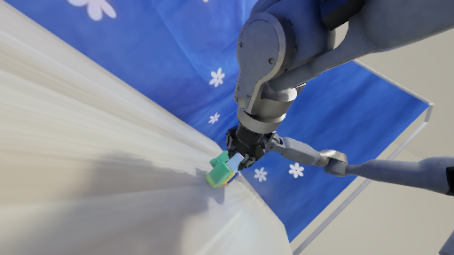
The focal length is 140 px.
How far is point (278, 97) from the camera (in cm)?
17.6
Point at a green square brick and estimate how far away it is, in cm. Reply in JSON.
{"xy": [216, 177], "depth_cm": 31.3}
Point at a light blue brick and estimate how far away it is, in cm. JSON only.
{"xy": [235, 161], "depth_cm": 36.0}
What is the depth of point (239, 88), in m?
0.164
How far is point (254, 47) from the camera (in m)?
0.125
